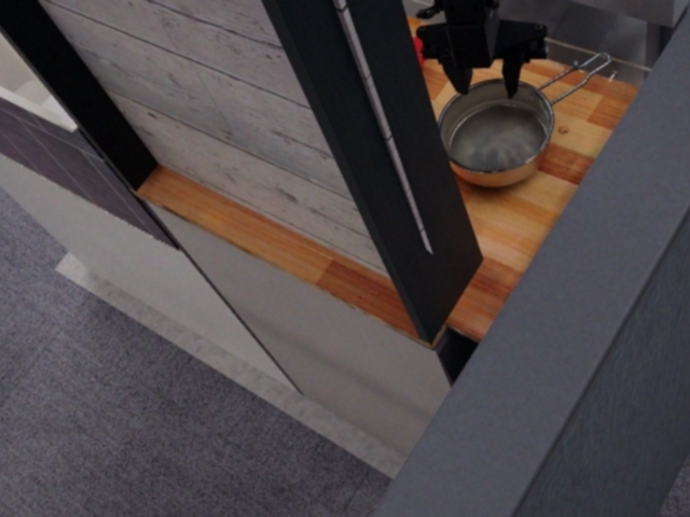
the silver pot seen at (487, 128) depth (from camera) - 79 cm.
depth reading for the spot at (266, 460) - 130 cm.
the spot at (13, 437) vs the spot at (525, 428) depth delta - 102 cm.
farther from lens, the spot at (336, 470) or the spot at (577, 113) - The spot at (336, 470).
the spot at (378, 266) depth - 73 cm.
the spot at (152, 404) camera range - 139 cm.
